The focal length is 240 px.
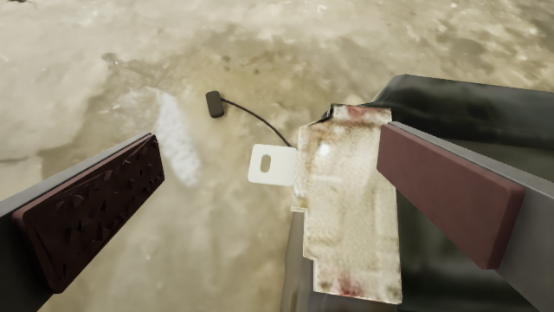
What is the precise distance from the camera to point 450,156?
6.0 cm

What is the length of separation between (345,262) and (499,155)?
0.403 feet

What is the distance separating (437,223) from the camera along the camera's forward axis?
6.4 centimetres

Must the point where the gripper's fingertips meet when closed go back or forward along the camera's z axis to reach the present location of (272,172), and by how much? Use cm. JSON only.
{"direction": "forward", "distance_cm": 5.8}

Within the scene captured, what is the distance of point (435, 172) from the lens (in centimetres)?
6.4

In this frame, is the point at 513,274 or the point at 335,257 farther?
the point at 335,257

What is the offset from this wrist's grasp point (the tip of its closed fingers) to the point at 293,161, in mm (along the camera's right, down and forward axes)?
(13, 5, 61)

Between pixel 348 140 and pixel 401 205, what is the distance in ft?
0.16

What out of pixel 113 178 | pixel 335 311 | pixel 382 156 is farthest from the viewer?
pixel 335 311

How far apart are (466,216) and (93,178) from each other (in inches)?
3.48

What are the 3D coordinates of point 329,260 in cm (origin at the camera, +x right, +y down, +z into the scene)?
(2.7, 5.3, 12.3)

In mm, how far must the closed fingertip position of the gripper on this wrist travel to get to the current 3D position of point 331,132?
68

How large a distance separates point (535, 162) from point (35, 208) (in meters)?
0.23

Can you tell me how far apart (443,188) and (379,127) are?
0.10 meters

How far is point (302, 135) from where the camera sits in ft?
0.50

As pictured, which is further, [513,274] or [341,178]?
[341,178]

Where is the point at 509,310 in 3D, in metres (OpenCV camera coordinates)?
(0.124, 0.083, 0.130)

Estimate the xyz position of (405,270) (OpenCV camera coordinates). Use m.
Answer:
(0.067, 0.060, 0.127)

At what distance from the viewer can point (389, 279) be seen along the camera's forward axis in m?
0.12

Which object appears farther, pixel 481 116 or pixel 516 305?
pixel 481 116

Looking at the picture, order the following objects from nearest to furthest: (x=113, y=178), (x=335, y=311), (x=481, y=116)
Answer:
(x=113, y=178), (x=335, y=311), (x=481, y=116)

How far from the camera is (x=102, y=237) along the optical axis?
0.06 metres

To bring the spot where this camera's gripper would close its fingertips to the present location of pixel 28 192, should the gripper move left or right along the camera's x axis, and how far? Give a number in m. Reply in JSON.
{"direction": "left", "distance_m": 0.048}

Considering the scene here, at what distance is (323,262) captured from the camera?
0.12 meters

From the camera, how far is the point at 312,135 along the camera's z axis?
0.498 ft

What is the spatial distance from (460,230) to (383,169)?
0.129 ft

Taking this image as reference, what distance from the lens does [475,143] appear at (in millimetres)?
156
